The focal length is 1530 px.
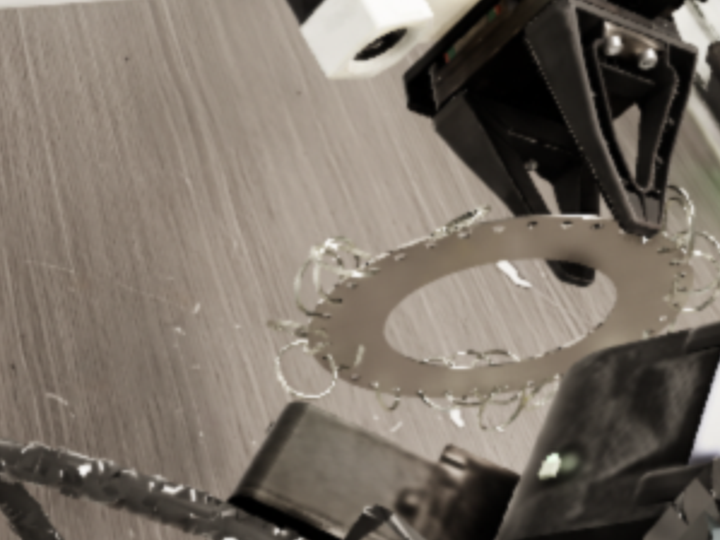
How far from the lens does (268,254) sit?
2.667ft

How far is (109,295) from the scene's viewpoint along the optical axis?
78.2 centimetres

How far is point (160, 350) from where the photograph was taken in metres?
0.756

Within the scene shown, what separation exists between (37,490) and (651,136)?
1.076 ft

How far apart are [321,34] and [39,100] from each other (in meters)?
0.438

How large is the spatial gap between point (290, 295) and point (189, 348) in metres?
0.064

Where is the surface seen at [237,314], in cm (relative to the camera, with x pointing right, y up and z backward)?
(-6.2, -2.3, -77.8)

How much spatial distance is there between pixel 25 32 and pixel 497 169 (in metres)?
0.492

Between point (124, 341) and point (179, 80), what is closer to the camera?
point (124, 341)

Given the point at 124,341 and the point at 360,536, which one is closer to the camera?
the point at 360,536

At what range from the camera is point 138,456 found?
0.706 m

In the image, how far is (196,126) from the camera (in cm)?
88.8

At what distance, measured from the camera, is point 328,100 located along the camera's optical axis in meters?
0.916

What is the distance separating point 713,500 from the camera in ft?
1.037

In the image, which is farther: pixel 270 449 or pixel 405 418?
pixel 405 418

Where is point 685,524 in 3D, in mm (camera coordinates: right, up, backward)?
(69, -54, -319)

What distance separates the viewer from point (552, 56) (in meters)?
0.513

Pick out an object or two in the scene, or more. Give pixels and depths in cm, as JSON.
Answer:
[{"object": "flat metal ring", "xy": [656, 288], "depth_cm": 54.9}]
